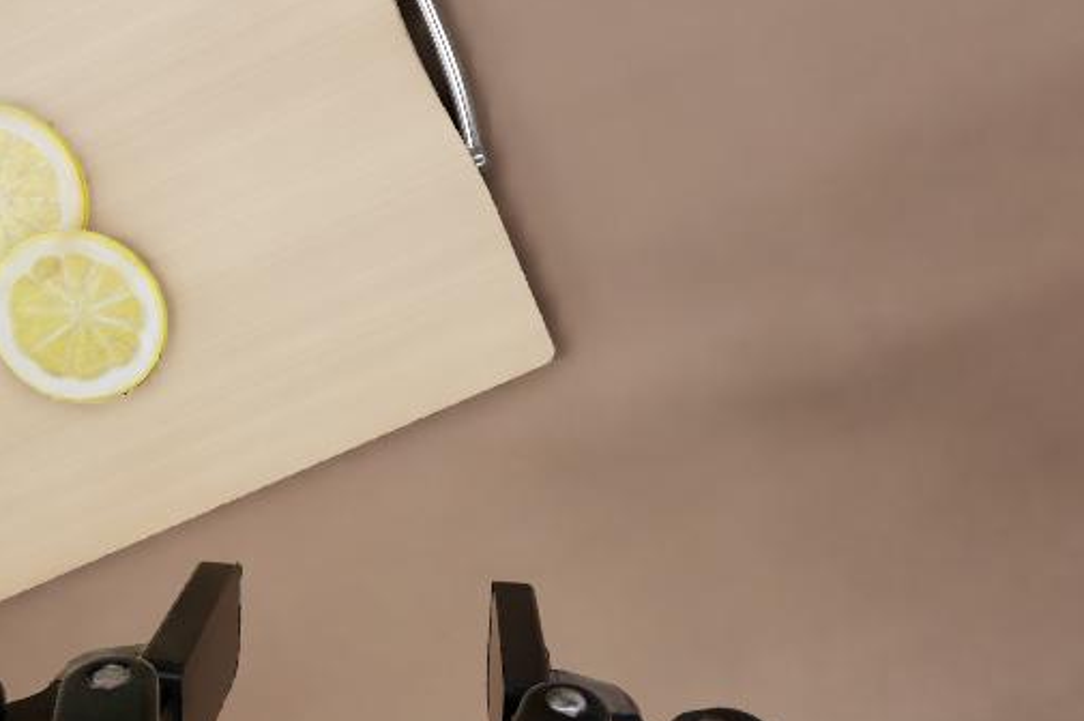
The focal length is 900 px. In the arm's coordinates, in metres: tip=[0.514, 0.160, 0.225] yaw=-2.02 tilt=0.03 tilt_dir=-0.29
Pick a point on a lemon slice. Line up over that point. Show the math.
Lemon slice: at (18, 177)
Spot straight below the gripper: (411, 419)
Gap right in the picture ≈ -0.135 m
Gap up in the picture ≈ 0.077 m
Picture right, in the arm's axes = (cos(yaw), sin(yaw)) = (cos(-2.02), sin(-2.02)) = (-0.434, -0.901)
Picture up, in the arm's axes = (-sin(yaw), cos(yaw)) = (0.901, -0.434)
Move = gap right × picture right + gap up × picture up = -0.135 × (-0.434, -0.901) + 0.077 × (0.901, -0.434) = (0.128, 0.088) m
Goal = tip + move = (0.514, 0.160) + (0.128, 0.088) = (0.642, 0.248) m
Length of the move = √(0.128² + 0.088²) = 0.155 m
Already lined up (within 0.02 m)? 0.155 ≥ 0.02, so no
